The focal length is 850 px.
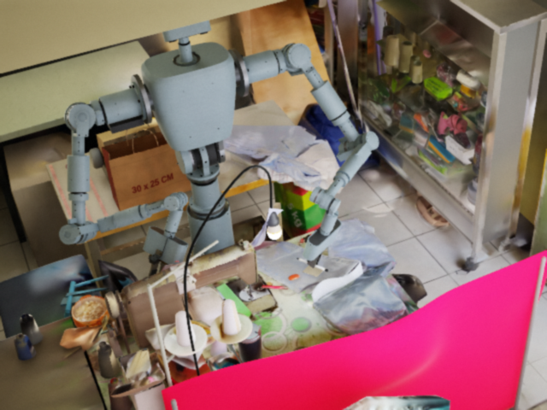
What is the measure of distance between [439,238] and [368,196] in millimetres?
485

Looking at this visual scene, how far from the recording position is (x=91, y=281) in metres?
3.042

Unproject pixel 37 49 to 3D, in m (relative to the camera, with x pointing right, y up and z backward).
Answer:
(-0.445, 0.292, -1.596)

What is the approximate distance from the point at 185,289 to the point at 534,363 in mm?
1920

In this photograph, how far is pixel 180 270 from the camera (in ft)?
8.918

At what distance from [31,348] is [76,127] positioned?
0.720m

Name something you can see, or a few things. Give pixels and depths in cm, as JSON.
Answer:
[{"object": "tapered cylinder", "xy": [109, 368], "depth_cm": 265.9}, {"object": "sewing machine", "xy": [237, 260], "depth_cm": 275.1}, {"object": "desk lamp", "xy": [276, 233], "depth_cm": 272.0}]

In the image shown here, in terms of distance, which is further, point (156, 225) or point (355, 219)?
point (156, 225)

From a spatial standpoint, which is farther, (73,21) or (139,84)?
(139,84)

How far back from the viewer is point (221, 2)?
5.570 feet

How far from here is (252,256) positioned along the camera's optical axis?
109.21 inches

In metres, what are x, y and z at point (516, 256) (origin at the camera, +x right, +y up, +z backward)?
(1.180, -0.251, -4.109)

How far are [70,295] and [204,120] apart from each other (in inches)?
30.93

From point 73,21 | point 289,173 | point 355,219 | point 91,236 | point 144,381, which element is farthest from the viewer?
point 289,173

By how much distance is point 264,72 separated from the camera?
288.5cm

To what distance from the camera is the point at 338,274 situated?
2936mm

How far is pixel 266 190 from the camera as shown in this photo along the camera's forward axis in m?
4.635

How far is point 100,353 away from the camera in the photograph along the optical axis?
8.599ft
